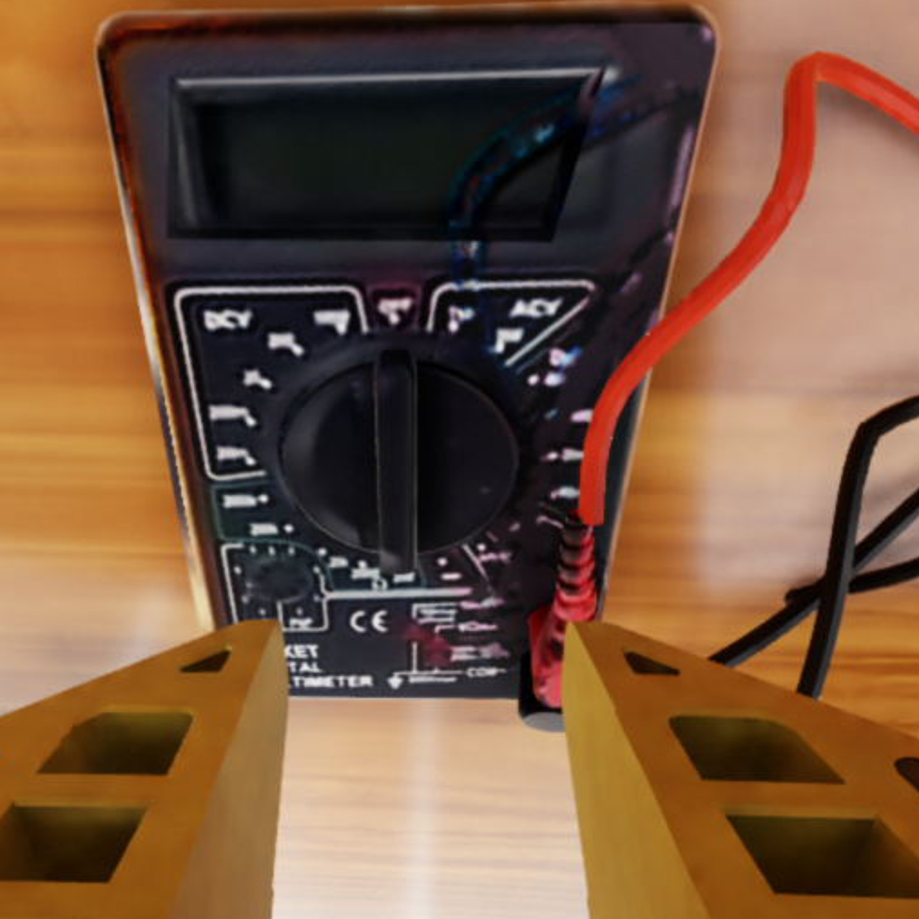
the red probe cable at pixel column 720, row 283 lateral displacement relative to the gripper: Right by 4 centimeters
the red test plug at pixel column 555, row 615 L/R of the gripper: Right
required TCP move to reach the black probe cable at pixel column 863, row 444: Right by 7 centimeters, up by 1 centimeter and forward by 4 centimeters
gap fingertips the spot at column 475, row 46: 7 centimeters
